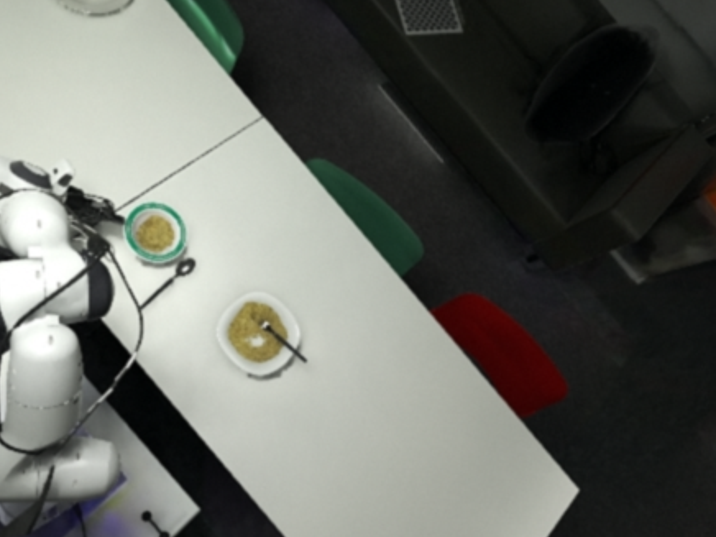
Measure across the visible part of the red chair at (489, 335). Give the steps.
Physical span ~ 47.4 cm
Endpoints: (457, 297), (548, 405)
Span in pixels = sqrt((548 - 457)**2 + (405 - 297)**2) = 141 px
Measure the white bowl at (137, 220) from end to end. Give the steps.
Physical span ~ 16.4 cm
Endpoints: (123, 232), (186, 232)
Span in pixels = 186 - 123 = 63 px
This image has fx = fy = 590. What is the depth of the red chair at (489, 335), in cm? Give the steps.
Depth = focal length * physical span / span in pixels = 590 * 47.4 / 141 = 198.3 cm
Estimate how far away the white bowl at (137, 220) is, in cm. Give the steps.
Depth = focal length * physical span / span in pixels = 590 * 16.4 / 63 = 153.6 cm
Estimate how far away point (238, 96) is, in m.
1.806
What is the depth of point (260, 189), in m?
1.739
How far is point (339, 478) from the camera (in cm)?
157.7
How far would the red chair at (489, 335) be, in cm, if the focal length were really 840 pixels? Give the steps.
Depth = focal length * physical span / span in pixels = 840 * 47.4 / 141 = 282.4 cm
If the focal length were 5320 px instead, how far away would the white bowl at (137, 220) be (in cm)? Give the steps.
Depth = focal length * physical span / span in pixels = 5320 * 16.4 / 63 = 1384.9 cm
